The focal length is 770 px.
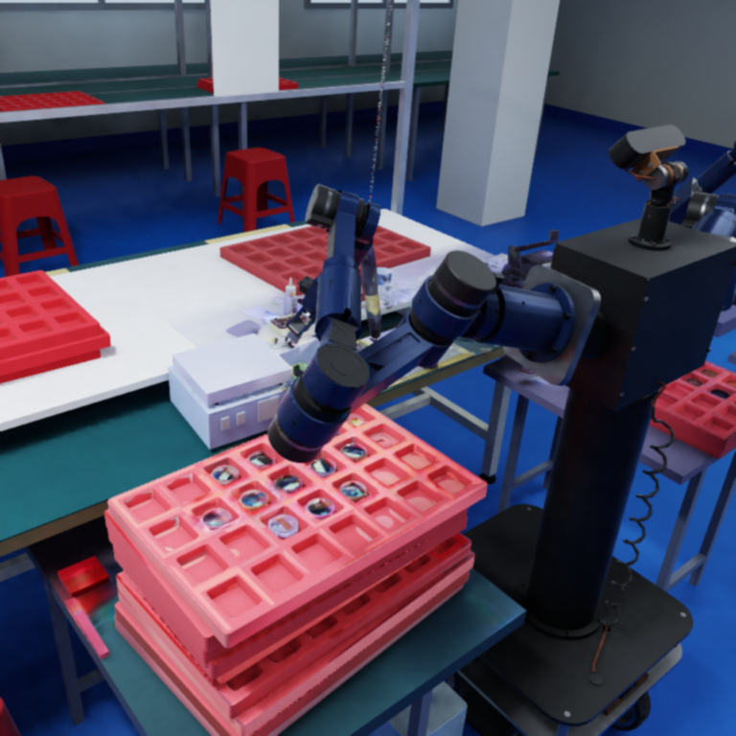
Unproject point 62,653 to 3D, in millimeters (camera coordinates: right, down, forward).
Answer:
(-675, 631, 1713)

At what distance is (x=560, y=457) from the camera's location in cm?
152.9

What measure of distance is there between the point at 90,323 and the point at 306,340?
1.642 ft

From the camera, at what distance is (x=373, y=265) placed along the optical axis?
1.884 meters

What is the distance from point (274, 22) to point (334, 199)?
123.4 cm

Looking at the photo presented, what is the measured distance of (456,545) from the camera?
141.4cm

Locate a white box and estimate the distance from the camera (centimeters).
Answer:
(247, 379), 156.6 centimeters

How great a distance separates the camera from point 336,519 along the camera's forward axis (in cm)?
124.0

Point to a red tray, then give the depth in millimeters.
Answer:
(262, 583), 1111 millimeters

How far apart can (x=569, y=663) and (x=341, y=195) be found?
3.568 ft

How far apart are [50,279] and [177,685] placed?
106.8cm

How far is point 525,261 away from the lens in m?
2.299

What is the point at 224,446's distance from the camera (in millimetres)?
1593

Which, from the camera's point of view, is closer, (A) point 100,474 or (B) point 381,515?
(B) point 381,515

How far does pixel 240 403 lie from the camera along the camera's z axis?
61.34 inches

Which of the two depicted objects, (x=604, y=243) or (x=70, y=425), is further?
(x=70, y=425)

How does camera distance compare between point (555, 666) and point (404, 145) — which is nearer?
point (555, 666)

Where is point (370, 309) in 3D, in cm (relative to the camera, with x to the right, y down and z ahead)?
(0.6, -14.7, 193.0)

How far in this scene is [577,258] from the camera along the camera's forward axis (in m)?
1.276
